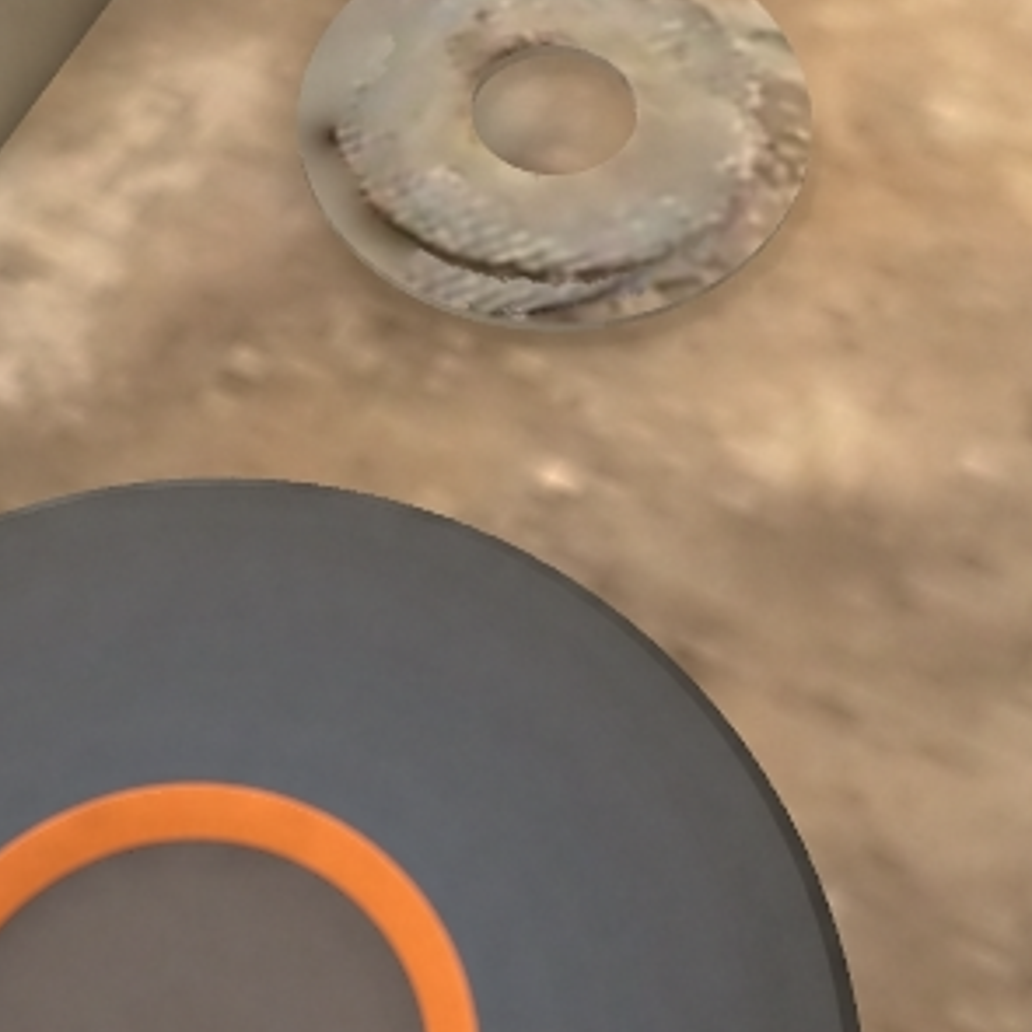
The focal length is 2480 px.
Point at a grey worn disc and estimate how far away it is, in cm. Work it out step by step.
Position in the image: (753, 110)
Edge pixels: (297, 127), (811, 127)
Size in pixels = 811 - 297 = 514 px
Real size ≈ 7.7 cm
Depth = focal length * real size / size in pixels = 2480 * 7.7 / 514 = 37.2 cm
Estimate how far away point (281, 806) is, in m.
0.205
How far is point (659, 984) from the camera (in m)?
0.196
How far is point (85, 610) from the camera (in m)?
0.216
